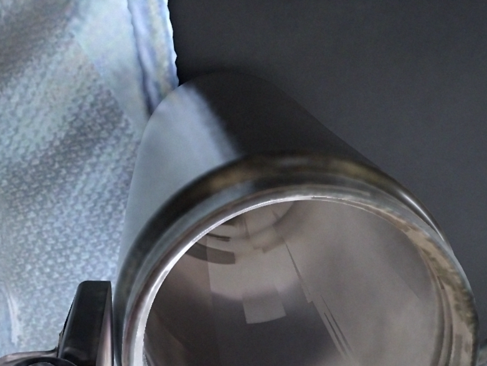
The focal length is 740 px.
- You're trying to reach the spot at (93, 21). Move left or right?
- The spot at (93, 21)? left.
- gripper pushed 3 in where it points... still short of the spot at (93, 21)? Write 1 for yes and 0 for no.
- 1
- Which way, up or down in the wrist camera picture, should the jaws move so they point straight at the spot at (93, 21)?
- Up, as the camera sees it.
